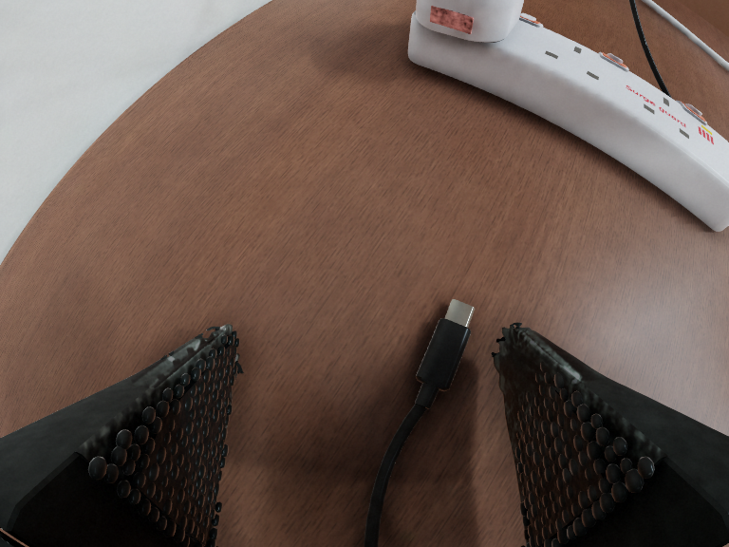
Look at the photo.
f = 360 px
Depth comparison of the spot at pixel (407, 164) and the black charger cable located at (377, 516): the farther is the spot at pixel (407, 164).
The picture puts the white power strip located at (610, 102) at a depth of 12.4 cm.
Between the spot at pixel (275, 269) and the black cable connector located at (436, 371), the one more in the foreground is the black cable connector located at (436, 371).
As the crow flies, the black cable connector located at (436, 371) to the white power strip located at (610, 102) is 13.9 cm.
The real-world distance between the white power cord located at (675, 23) and the spot at pixel (407, 164) is approximately 40.3 cm.
The white power cord located at (675, 23) lies at roughly 22.3 cm from the camera.
